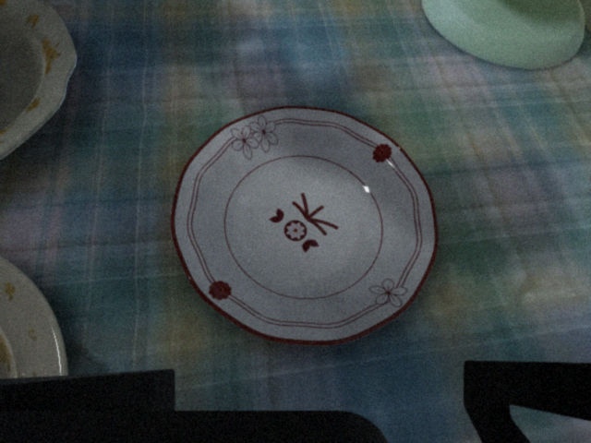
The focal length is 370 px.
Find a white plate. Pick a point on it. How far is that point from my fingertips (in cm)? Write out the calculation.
Where the fingertips would meet: pixel (318, 387), depth ≈ 11.5 cm
White plate: pixel (279, 189), depth ≈ 29.0 cm
Forward = object depth - fingertip depth = 29.0 - 11.5 = 17.5 cm
Right of the fingertips ≈ -2.0 cm
Down from the fingertips ≈ -7.7 cm
Total distance = √(forward² + right² + down²) = √(17.5² + (-2.0)² + (-7.7)²) = 19.2 cm
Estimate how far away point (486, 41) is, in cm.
37.7
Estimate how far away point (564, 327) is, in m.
0.266
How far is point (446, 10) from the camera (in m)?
0.391
